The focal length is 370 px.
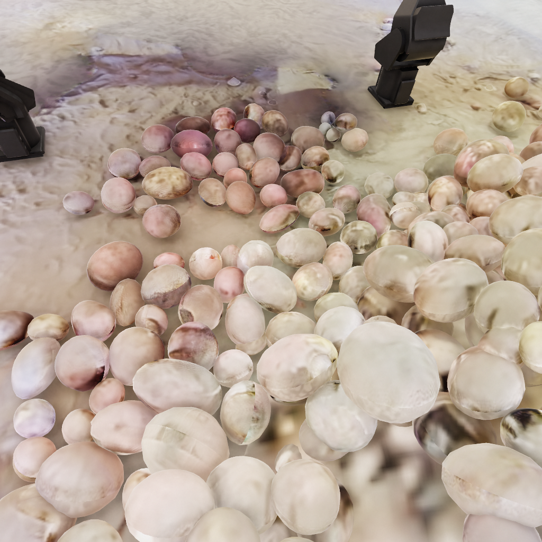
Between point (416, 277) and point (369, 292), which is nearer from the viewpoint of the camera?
point (416, 277)

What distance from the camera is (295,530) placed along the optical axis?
0.238 m

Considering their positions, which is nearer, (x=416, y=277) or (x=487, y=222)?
(x=416, y=277)

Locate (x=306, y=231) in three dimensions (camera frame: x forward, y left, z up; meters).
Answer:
(0.422, -0.041, 0.045)

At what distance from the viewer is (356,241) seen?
1.430 feet

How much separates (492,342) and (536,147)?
1.180 ft

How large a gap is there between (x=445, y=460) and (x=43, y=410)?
314 mm

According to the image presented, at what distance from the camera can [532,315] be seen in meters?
0.248

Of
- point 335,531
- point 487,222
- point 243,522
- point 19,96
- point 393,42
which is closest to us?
point 243,522

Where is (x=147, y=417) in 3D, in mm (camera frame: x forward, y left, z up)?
(309, 103, -123)

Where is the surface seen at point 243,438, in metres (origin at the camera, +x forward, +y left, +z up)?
(0.307, 0.023, -0.139)

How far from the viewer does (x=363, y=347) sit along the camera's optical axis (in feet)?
0.712

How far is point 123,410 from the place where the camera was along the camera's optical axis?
0.305 m

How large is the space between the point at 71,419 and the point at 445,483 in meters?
0.288

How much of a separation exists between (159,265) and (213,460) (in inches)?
8.49

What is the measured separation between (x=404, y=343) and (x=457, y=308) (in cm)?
8.2

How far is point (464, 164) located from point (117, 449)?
17.90 inches

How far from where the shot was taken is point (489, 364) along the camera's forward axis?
0.237 metres

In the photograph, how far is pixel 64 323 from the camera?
369mm

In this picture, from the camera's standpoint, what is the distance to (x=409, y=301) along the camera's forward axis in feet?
1.087

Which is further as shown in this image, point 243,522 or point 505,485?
point 243,522

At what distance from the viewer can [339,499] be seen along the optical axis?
24.6 centimetres

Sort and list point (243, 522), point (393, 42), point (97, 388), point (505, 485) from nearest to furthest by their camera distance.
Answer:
1. point (505, 485)
2. point (243, 522)
3. point (97, 388)
4. point (393, 42)
